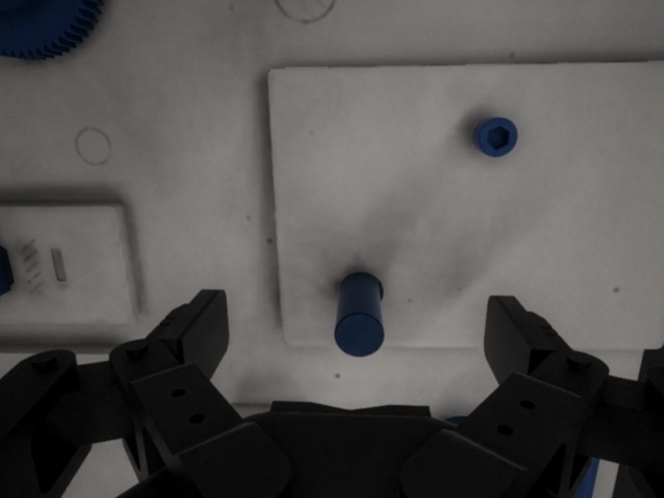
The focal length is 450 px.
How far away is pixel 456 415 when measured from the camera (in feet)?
0.679

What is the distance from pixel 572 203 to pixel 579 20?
63 millimetres

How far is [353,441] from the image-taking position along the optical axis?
0.078 metres

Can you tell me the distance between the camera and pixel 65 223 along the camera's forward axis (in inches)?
7.06

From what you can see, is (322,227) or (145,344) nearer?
(145,344)

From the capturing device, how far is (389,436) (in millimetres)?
79

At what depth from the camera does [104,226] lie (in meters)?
0.179

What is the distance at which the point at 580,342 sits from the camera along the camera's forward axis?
0.178 m

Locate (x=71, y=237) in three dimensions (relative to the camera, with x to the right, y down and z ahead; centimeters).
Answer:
(-10.4, -0.4, 18.1)

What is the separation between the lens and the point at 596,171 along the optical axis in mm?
157

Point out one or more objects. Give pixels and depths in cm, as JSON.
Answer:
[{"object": "small blue cylinder", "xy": [486, 139], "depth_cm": 14.3}, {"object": "blue peg", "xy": [362, 325], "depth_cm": 14.1}]

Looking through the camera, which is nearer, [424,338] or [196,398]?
[196,398]

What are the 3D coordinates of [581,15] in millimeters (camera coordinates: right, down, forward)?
(86, -80, 155)

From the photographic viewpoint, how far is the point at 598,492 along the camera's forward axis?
0.216 metres

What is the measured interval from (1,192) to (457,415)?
21.8 cm

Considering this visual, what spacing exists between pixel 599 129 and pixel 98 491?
267 mm

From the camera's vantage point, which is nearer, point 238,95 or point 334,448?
point 334,448

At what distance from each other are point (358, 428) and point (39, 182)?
0.171m
